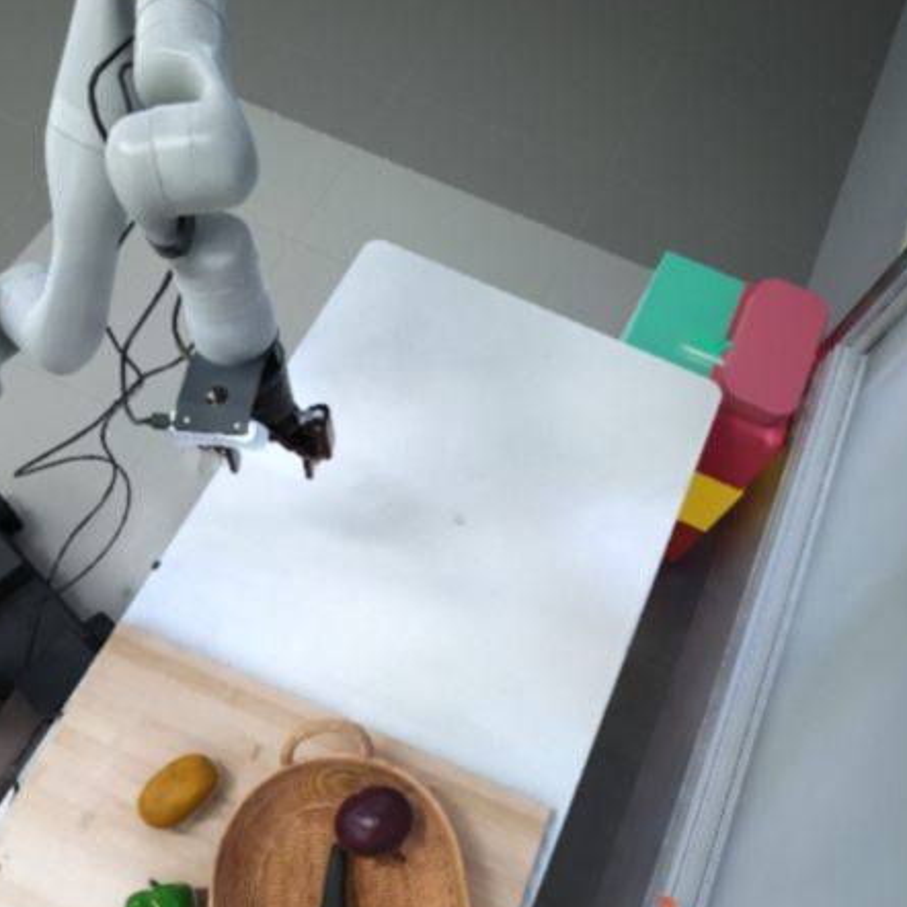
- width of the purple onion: 8.6 centimeters
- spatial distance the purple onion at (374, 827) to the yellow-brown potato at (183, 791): 21.3 centimeters
